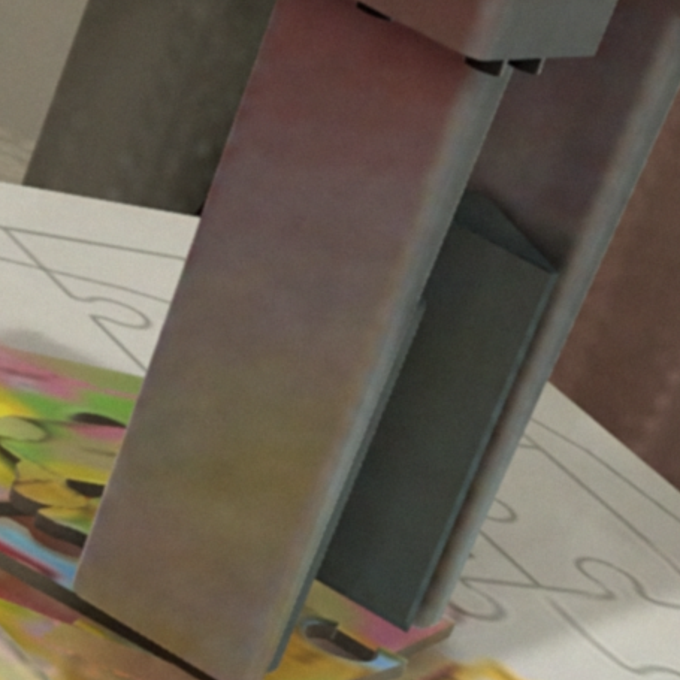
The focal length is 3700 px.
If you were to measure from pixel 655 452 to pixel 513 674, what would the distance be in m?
0.200

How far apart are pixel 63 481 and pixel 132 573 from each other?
0.046 metres

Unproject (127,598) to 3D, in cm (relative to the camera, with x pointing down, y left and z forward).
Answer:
(2.6, 2.1, 37.4)

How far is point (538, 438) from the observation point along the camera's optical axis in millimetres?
513

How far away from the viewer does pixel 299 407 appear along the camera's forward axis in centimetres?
36.1

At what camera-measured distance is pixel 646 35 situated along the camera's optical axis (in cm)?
38.5

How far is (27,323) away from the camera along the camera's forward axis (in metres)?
0.478

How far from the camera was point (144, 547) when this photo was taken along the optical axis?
372 millimetres

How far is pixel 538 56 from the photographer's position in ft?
1.104

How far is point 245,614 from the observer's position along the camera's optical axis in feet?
1.205

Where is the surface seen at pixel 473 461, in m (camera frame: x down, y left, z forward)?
(0.013, -0.014, 0.396)

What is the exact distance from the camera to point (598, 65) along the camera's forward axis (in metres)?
0.388

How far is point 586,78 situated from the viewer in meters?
0.389

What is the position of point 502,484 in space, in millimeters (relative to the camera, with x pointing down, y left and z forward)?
(19, -22, 488)
